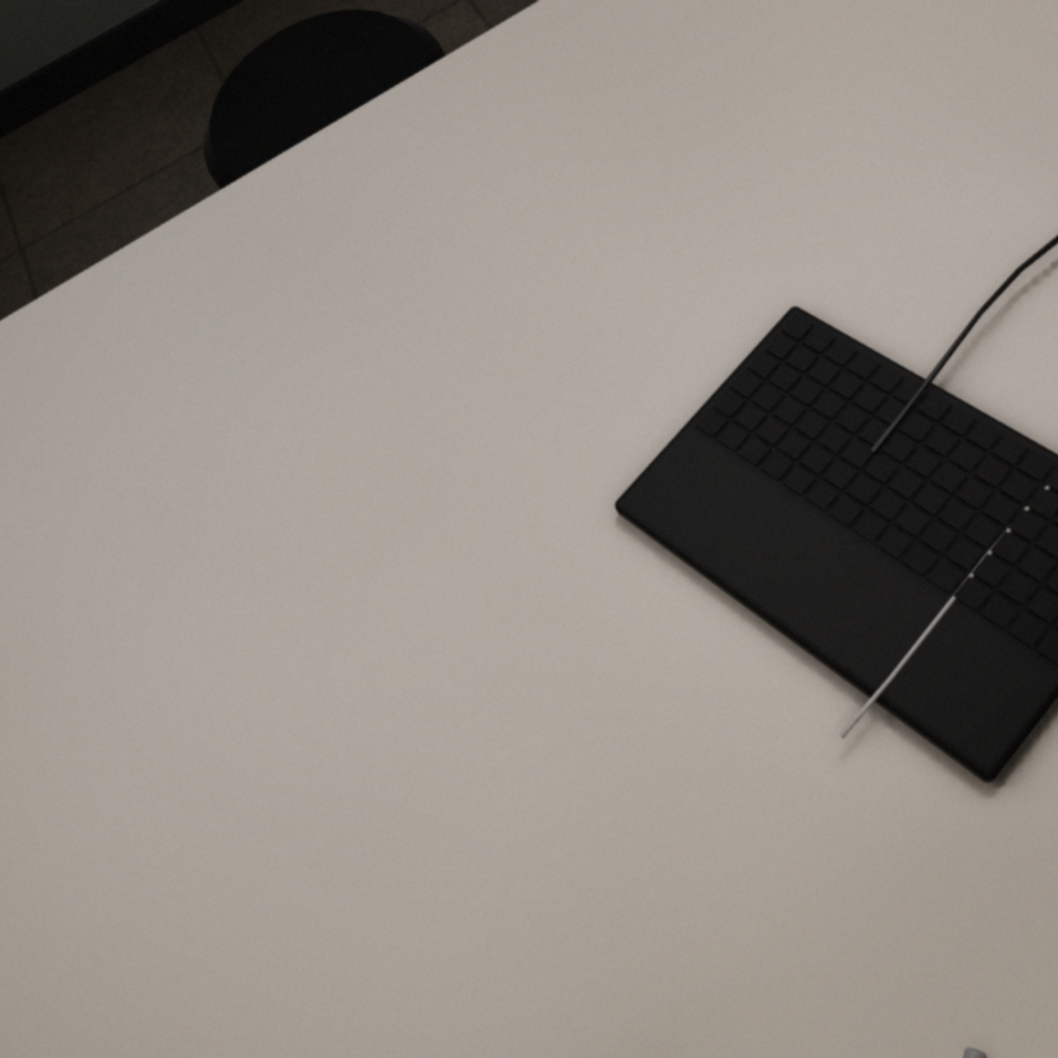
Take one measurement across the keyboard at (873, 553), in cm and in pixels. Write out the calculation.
Actual size ≈ 19.9 cm
Edge pixels: (803, 649), (979, 410)
Size in pixels = √((979 - 803)² + (649 - 410)²) = 297 px
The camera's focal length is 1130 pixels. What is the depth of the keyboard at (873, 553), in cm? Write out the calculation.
Depth = focal length · actual size / size in pixels = 1130 · 19.9 / 297 = 75.7 cm
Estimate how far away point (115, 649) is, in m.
0.832
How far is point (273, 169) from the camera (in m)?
1.012
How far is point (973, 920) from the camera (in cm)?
62.7
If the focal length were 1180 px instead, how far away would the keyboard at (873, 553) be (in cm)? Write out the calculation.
Depth = focal length · actual size / size in pixels = 1180 · 19.9 / 297 = 79.1 cm
